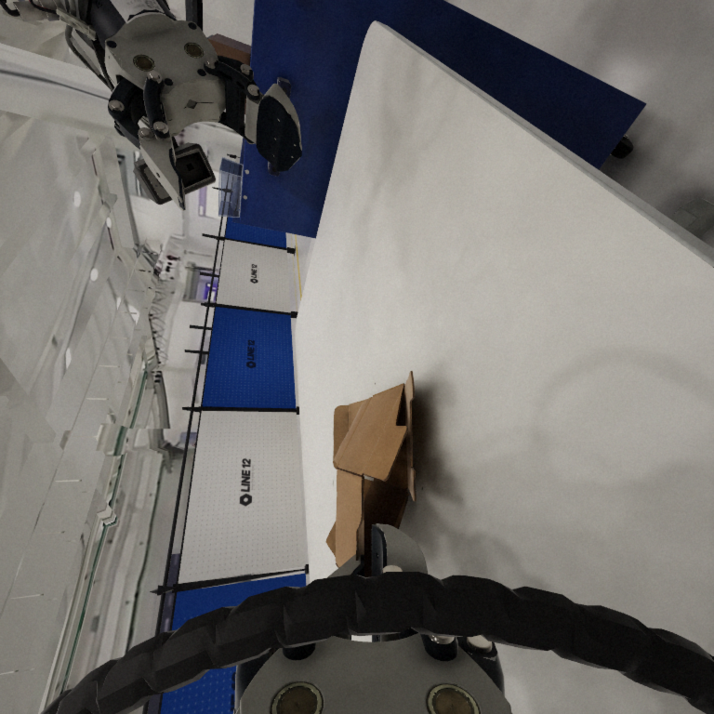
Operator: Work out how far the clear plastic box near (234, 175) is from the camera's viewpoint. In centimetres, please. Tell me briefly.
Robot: 62 centimetres.
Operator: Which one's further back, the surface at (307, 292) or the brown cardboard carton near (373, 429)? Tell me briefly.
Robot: Probably the surface at (307, 292).
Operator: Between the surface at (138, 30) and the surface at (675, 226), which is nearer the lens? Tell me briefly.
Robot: That would be the surface at (675, 226).
